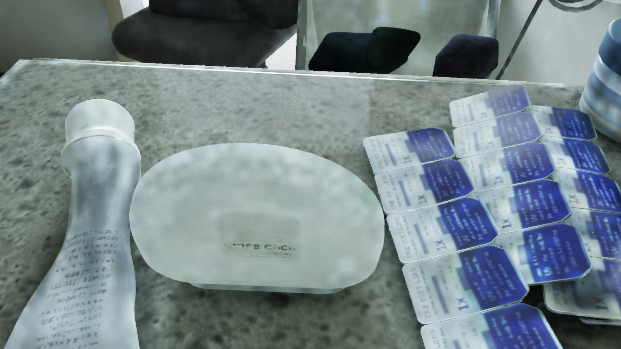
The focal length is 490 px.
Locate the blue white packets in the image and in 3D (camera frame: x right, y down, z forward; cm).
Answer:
[502, 344], at (6.8, 6.0, 17.3)

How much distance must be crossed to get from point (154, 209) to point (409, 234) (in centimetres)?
11.9

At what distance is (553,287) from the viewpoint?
0.625 feet

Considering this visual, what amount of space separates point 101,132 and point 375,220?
0.14m

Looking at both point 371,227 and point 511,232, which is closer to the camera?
point 371,227

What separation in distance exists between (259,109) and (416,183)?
0.11 metres

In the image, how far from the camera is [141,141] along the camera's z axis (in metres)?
0.27

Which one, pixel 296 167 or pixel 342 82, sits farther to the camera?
pixel 342 82

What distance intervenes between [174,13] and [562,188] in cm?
139.5

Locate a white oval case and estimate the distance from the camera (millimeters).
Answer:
(223, 237), 149 millimeters

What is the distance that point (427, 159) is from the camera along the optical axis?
0.828 feet

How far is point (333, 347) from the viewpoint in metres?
0.18

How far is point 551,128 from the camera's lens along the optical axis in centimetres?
27.2

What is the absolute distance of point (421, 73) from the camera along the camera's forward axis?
1205 mm

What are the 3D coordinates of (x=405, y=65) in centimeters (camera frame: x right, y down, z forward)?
(23.2, -26.7, 120.5)

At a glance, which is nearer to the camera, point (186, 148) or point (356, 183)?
point (356, 183)

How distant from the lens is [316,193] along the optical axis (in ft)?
0.43

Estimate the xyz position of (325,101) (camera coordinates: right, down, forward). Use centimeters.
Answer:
(0.9, -4.6, 31.0)

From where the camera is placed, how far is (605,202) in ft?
0.73
